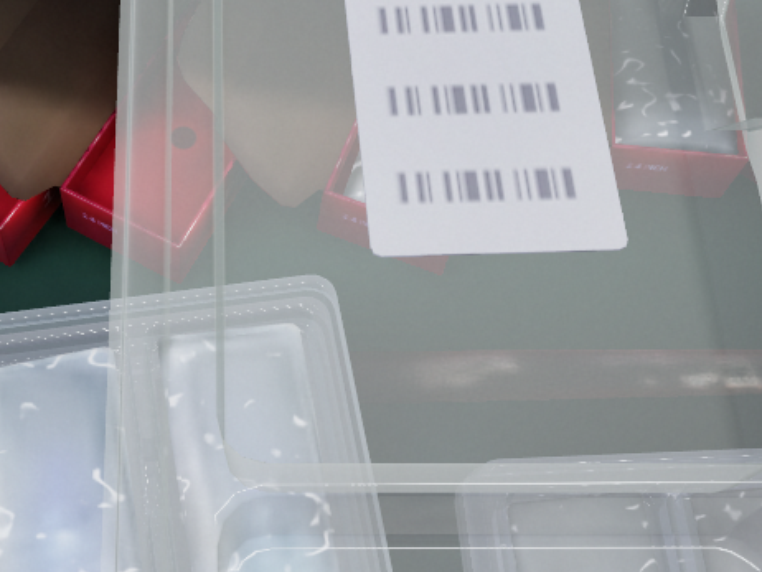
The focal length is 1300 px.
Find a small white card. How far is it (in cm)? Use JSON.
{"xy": [462, 70], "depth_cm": 19.9}
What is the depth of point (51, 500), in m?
0.523
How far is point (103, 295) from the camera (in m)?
0.673
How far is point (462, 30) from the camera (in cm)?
20.3
